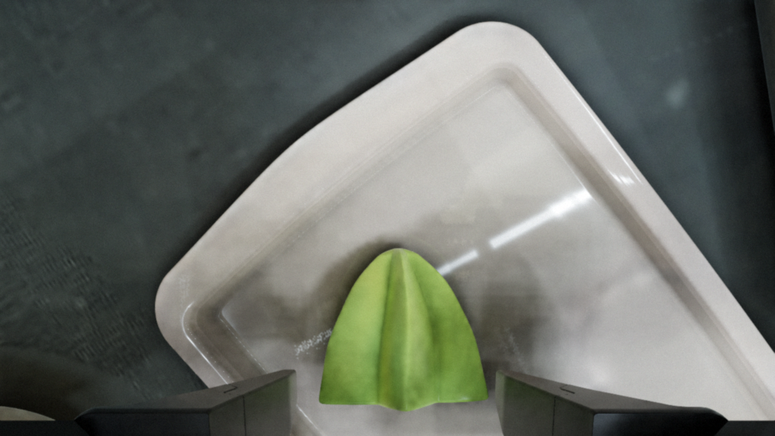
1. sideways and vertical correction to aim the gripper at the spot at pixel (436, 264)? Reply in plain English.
Pointing the fingers straight at the spot at pixel (436, 264) calls for a shift of 14 millimeters right and 31 millimeters up.
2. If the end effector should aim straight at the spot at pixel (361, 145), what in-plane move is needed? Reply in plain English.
Lining up the fingers on the spot at pixel (361, 145) means moving them 11 millimeters left and 71 millimeters up.
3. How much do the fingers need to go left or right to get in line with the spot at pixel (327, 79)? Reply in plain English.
The lateral shift required before the jaws line up with the spot at pixel (327, 79) is 21 millimeters left.
